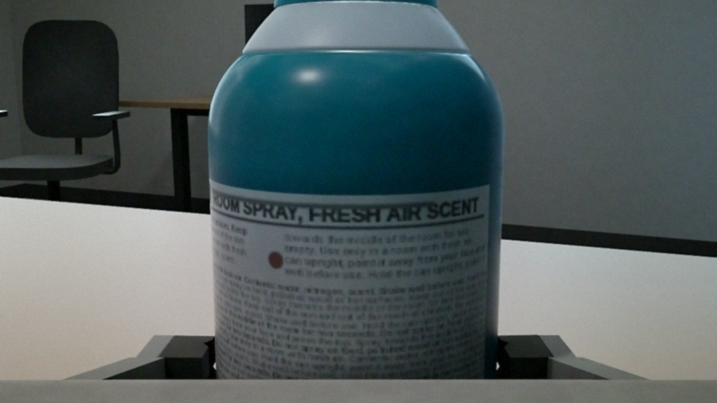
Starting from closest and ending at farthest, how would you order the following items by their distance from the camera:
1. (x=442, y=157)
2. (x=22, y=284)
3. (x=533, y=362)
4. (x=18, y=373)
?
1. (x=442, y=157)
2. (x=533, y=362)
3. (x=18, y=373)
4. (x=22, y=284)

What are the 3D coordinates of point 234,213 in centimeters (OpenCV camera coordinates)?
(-2.4, 0.2, 14.4)

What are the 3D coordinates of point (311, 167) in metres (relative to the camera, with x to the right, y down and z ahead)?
(-0.009, -0.006, 0.133)

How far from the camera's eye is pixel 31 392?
11.7 centimetres

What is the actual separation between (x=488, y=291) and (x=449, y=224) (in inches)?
0.83

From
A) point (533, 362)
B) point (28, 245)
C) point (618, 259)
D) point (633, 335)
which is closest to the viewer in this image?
point (533, 362)

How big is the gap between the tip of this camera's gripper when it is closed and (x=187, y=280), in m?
0.386

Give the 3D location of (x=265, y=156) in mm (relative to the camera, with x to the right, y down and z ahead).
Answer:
(-17, -8, 136)

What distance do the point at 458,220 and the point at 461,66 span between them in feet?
0.099

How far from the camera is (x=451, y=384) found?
0.121 m

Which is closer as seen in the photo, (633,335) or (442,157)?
(442,157)

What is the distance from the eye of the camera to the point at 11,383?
0.401 feet

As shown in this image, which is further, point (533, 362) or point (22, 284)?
point (22, 284)

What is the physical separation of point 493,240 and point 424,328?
25 mm

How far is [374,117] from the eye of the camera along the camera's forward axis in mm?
131

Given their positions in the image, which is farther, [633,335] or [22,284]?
[22,284]

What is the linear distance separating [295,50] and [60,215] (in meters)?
0.705

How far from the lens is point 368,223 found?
0.438 ft

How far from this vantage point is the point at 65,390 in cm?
11.8

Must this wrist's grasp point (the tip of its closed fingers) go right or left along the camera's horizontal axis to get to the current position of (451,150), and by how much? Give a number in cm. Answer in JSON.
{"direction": "right", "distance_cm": 1.8}

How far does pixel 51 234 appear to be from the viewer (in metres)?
0.688

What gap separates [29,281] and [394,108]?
483 millimetres

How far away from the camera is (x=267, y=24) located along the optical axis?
5.87 inches

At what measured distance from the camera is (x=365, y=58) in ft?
0.442

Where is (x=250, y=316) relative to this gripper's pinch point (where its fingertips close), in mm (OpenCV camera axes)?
(-21, -17, -33)

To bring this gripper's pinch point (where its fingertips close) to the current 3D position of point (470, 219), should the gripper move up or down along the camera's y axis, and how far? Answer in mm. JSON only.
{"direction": "up", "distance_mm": 36}

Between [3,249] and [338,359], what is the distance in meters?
0.579
